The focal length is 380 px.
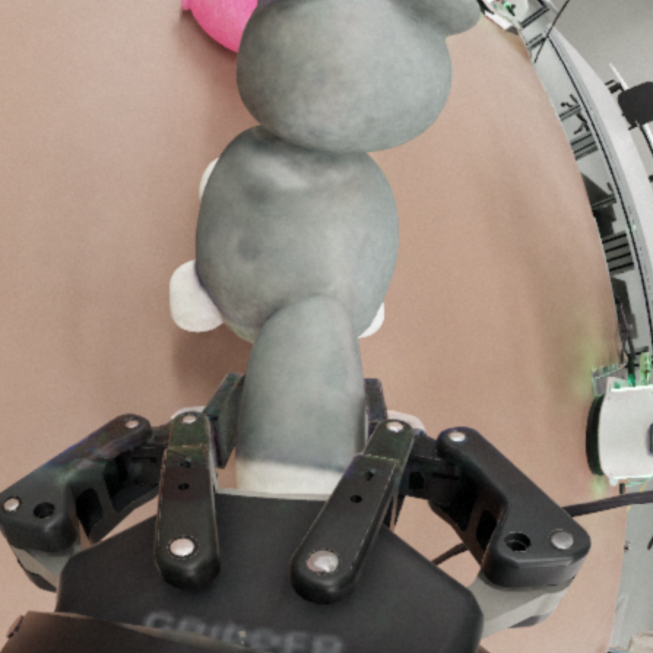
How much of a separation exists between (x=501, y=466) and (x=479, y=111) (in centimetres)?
57.8

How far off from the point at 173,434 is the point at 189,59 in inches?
12.88

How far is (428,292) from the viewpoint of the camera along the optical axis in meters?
0.352

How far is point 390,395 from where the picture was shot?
0.309 meters

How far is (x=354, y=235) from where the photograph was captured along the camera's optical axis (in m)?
0.171

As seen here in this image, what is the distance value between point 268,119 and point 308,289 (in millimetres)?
73

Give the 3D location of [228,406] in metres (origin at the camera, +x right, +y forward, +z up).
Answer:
(-0.035, 0.131, -0.029)

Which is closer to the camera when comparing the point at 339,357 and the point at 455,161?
the point at 339,357

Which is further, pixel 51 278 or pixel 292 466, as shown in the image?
pixel 51 278

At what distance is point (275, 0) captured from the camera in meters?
0.110

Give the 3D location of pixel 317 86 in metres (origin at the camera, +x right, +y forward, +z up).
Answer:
(-0.003, 0.111, 0.080)

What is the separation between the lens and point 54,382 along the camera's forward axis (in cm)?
19.0

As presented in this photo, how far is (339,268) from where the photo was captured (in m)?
0.167

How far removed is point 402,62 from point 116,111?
235 mm

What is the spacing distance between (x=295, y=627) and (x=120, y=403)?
20.1 cm

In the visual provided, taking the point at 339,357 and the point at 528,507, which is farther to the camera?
the point at 339,357

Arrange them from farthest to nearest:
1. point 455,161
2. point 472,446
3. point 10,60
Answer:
point 455,161 > point 10,60 > point 472,446

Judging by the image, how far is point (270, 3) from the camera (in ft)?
0.361

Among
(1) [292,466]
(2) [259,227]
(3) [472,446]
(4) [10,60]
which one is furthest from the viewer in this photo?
(4) [10,60]

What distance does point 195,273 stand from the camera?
0.182m

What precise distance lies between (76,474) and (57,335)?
0.516 ft

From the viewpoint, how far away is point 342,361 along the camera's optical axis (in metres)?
0.140

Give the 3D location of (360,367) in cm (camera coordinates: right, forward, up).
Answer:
(1.3, 14.6, -1.6)
